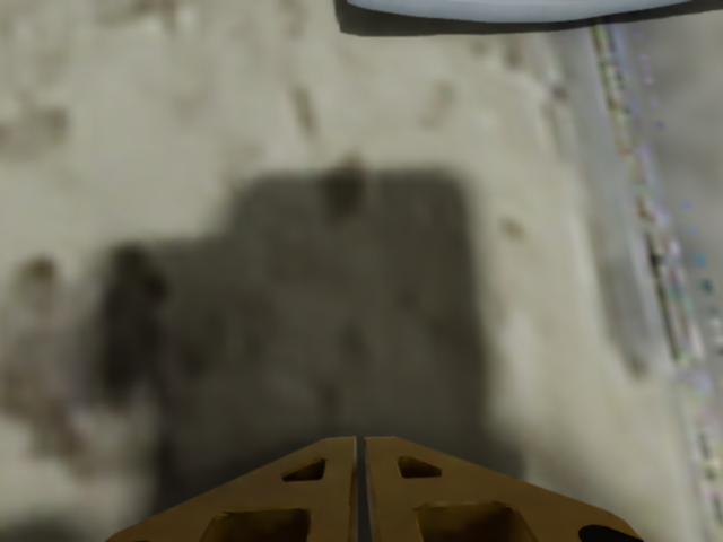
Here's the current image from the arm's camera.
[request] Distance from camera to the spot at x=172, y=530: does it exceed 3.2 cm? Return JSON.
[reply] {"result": true}
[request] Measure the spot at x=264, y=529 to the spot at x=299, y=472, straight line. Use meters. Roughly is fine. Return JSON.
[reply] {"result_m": 0.01}
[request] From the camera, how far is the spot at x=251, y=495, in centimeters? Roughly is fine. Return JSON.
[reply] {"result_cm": 7}
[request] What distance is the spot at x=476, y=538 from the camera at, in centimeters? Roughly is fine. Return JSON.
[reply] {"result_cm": 7}
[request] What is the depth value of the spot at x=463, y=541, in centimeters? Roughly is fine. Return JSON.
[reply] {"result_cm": 7}
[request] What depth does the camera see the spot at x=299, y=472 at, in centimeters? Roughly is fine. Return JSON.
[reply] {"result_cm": 8}
